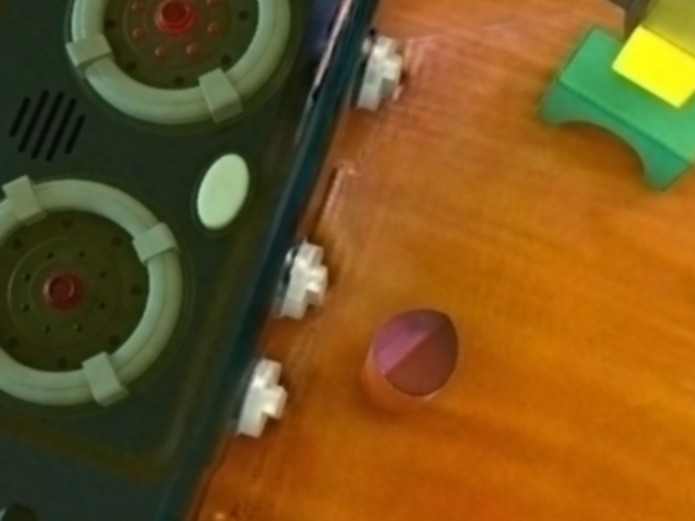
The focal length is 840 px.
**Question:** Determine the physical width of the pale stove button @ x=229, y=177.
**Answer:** Approx. 0.7 inches

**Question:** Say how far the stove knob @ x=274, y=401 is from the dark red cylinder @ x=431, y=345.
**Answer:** Approx. 2.7 inches

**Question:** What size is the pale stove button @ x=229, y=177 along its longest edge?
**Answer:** Approx. 1.1 inches

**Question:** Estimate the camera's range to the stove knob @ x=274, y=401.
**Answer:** Approx. 11.9 inches

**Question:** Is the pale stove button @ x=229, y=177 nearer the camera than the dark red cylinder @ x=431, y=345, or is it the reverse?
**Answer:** The dark red cylinder

